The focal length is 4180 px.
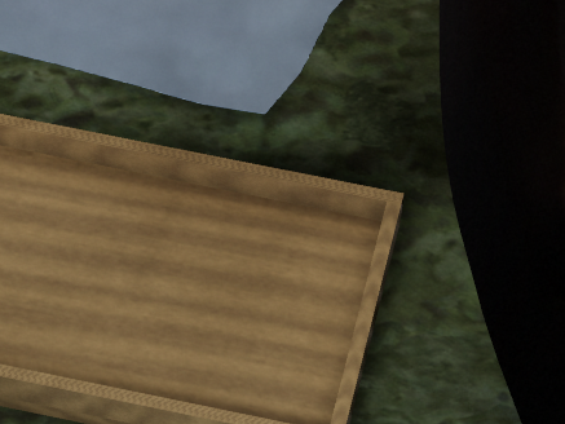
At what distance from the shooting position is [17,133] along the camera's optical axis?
7.569ft

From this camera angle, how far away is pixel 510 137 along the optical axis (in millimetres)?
1887

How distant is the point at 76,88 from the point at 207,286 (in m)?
0.166

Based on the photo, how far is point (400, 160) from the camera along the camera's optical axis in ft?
7.677

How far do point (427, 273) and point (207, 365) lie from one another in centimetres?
14.3

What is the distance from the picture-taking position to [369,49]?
2394mm

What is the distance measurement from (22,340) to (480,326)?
0.248m

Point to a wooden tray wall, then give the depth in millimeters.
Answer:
(181, 159), 2296 millimeters

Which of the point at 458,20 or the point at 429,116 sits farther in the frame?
the point at 429,116

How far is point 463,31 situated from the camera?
5.910ft

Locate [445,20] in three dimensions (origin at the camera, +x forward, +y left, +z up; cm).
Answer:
(178.1, -6.9, 8.2)

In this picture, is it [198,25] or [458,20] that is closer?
[458,20]

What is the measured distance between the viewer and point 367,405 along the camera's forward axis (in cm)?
222.4

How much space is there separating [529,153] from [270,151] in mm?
452

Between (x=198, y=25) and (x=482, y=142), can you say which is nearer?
(x=482, y=142)

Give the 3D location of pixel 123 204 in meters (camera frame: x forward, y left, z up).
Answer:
(2.295, 0.087, 0.004)

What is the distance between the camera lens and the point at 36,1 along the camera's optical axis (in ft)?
7.872

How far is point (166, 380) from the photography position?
221.6 cm
